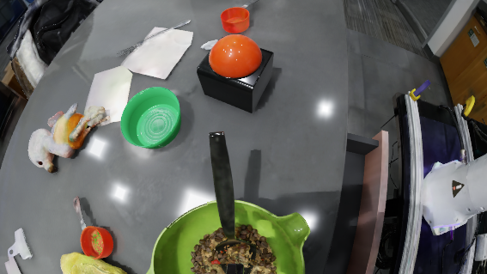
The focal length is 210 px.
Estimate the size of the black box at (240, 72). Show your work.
Actual span ≈ 12.3 cm
Endpoints: (206, 55), (266, 85)
Span in pixels = sqrt((266 - 206)^2 + (85 - 55)^2) = 67 px
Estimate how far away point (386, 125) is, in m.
1.349
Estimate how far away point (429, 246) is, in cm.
30.5
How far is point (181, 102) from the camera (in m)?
0.403
